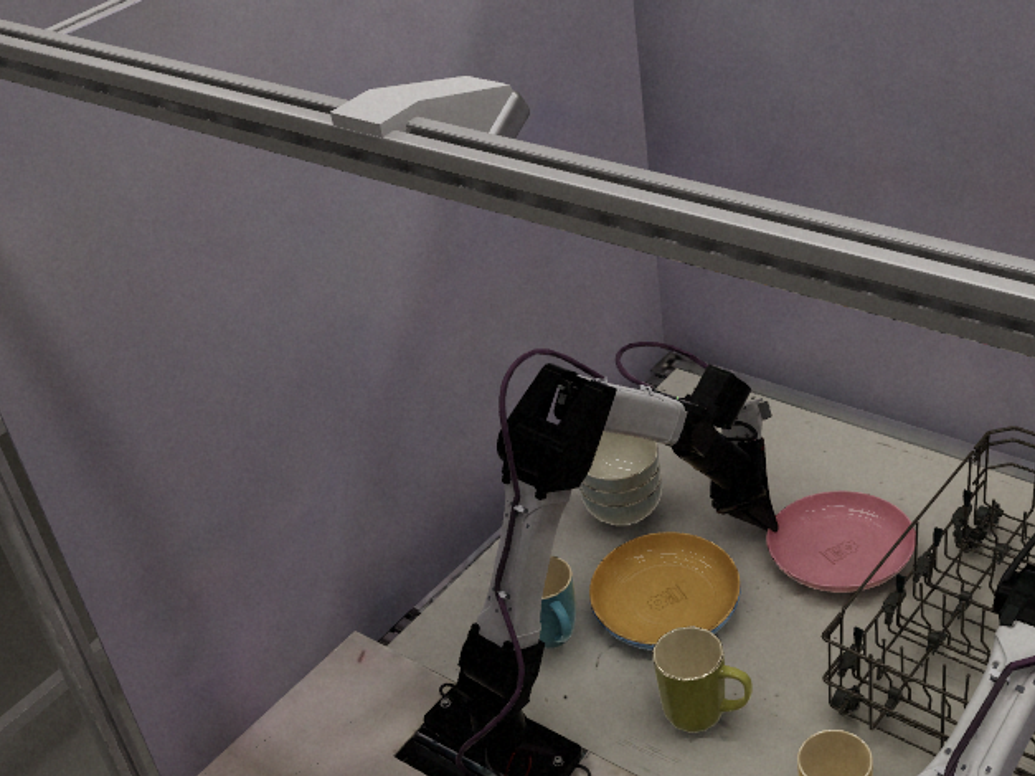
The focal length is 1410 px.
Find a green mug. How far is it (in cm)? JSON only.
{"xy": [685, 662], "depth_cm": 170.6}
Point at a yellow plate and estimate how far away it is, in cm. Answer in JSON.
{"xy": [628, 593], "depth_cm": 187.0}
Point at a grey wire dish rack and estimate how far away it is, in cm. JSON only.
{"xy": [841, 700], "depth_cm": 165.2}
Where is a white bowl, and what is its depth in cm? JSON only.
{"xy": [624, 519], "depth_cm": 194.6}
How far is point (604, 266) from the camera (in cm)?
212.1
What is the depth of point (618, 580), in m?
1.887
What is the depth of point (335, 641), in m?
1.848
